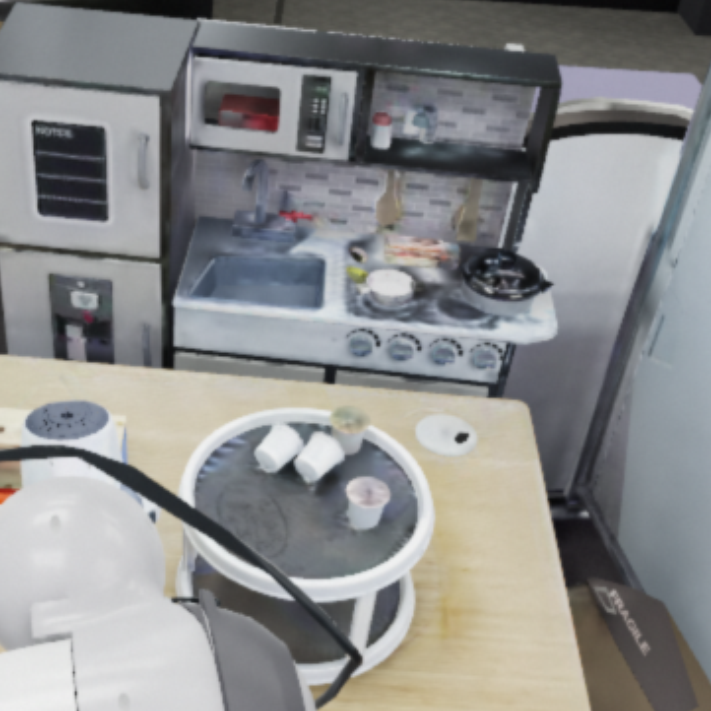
> How far does point (x=32, y=107) sit from the white cup at pixel (x=367, y=515) in metres?
0.84
> How far would I have to move to get from point (x=509, y=166) to point (x=4, y=257) in a straight line in metres?
0.87
> Quick one: point (x=509, y=166) or the white cup at pixel (x=367, y=515), which is farther out from the camera?
point (x=509, y=166)
> What's the length of the vector from point (x=304, y=706) to point (x=684, y=511) in metres?
1.86
> How much distance separates the camera from point (x=420, y=103) in metres?
1.96
> Is point (x=453, y=52) out past 0.9 meters from the camera? Write 1 for yes and 0 for no.
1
